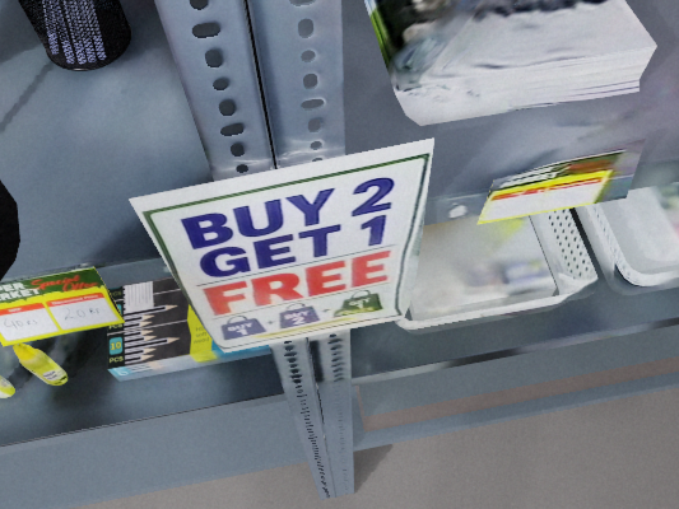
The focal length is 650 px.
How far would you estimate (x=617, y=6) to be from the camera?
1.803ft

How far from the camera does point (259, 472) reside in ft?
5.497

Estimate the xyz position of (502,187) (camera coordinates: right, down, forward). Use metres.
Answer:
(0.128, -0.053, 0.512)

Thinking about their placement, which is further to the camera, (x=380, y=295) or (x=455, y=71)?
(x=380, y=295)

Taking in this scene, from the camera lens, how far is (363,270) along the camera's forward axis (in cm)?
57.0

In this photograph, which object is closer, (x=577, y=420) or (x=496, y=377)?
(x=496, y=377)

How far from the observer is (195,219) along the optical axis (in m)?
0.465

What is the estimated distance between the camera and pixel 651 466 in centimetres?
165.9

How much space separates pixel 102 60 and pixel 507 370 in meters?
0.857

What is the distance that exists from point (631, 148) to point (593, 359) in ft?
2.523

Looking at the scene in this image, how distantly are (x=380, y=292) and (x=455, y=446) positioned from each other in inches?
47.63

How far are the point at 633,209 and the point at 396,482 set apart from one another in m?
1.001

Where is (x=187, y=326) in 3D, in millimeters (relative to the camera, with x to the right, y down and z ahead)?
(-201, 95, 865)

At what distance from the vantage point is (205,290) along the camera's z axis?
547 mm

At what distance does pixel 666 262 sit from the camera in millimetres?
900

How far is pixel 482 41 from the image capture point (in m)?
0.534

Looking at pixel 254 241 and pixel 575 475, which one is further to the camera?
pixel 575 475
